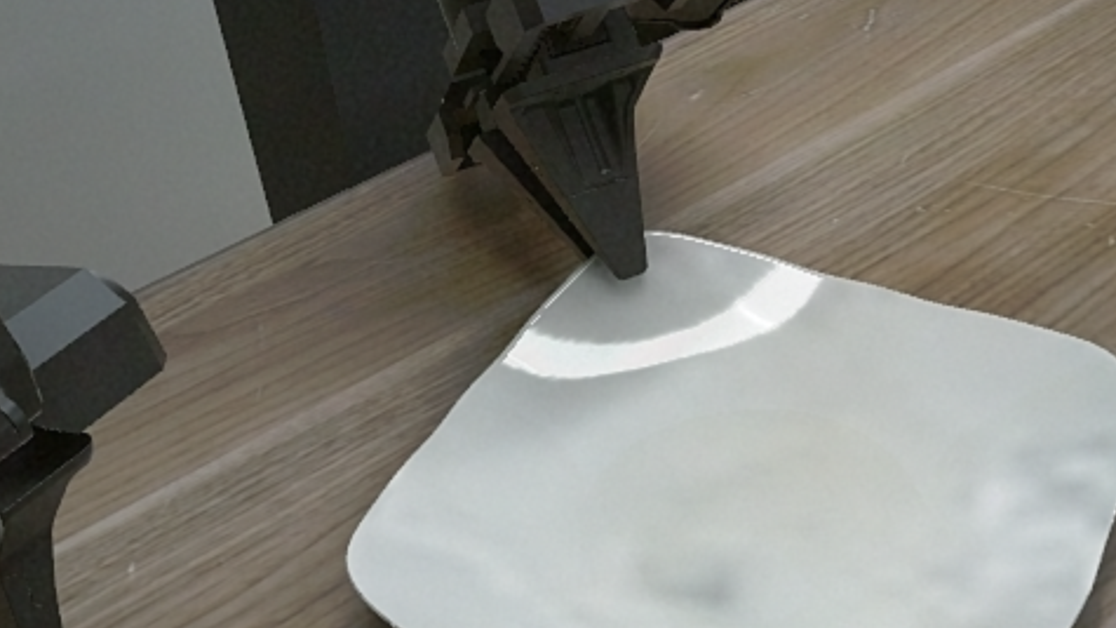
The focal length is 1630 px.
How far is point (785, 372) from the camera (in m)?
0.561
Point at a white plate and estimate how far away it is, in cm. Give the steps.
Pixel: (656, 542)
Opposite edges: (432, 434), (1082, 605)
Apparent size = √((1082 - 432)² + (605 - 434)²) = 672 px
True size ≈ 21.2 cm
Distance = focal length × true size / apparent size = 1630 × 21.2 / 672 = 51.4 cm
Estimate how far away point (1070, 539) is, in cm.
48.5
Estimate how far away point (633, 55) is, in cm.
55.1
